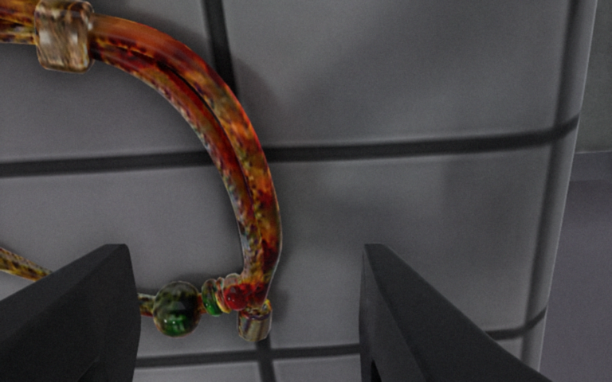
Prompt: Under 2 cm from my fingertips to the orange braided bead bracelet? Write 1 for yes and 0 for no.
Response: 0

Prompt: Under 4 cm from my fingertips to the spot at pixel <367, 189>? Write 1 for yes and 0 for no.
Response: 1

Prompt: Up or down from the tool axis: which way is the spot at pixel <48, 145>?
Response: up

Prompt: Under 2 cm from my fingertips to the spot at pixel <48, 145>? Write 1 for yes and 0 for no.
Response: 0

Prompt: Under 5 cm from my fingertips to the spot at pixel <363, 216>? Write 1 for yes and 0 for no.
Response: 1

